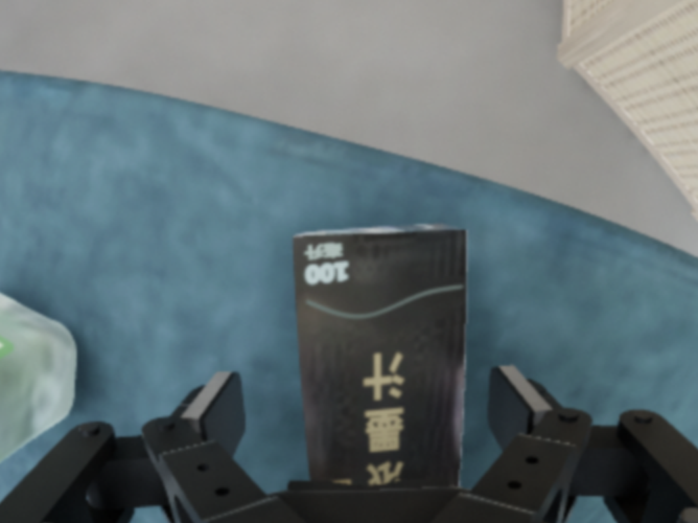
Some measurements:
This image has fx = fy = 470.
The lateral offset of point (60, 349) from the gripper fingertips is 12 cm to the left.
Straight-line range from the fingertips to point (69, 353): 12 cm.
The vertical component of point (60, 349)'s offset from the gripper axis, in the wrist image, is 1 cm up.
